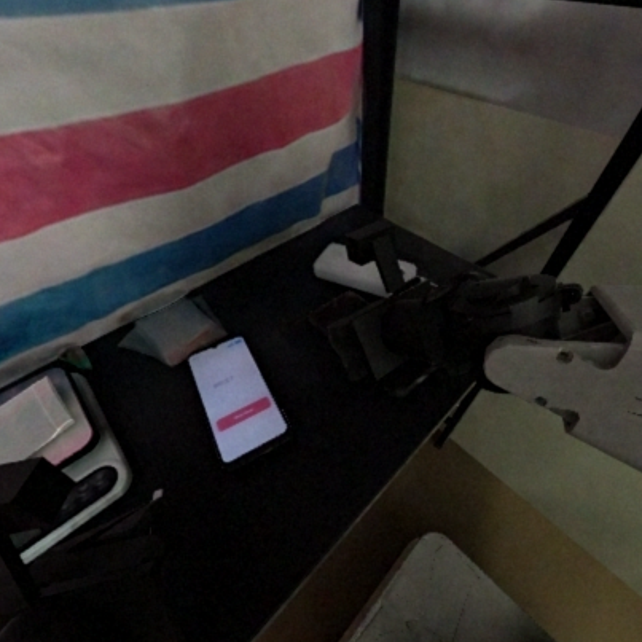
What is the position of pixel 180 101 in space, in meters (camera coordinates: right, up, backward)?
(-0.118, 0.198, -0.339)

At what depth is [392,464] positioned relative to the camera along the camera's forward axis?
28.0 centimetres

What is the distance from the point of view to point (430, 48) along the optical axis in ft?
1.497

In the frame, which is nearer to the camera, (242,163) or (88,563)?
(88,563)

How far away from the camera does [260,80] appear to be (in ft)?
1.252

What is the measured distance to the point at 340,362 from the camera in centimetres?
37.6

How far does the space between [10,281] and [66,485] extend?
273 mm

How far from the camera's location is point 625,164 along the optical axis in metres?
0.280

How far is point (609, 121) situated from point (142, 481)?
0.640m

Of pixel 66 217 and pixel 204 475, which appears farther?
pixel 66 217

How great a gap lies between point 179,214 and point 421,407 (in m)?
0.362

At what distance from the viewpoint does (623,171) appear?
0.283 m

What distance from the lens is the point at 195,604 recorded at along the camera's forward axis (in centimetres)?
23.2

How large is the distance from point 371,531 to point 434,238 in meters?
0.829

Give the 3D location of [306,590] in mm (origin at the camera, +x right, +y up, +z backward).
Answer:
(-18, -748, -731)

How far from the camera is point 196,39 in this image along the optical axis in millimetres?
327

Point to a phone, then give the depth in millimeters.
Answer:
(234, 411), 338 millimeters

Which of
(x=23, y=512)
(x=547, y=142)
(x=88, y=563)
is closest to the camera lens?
(x=23, y=512)
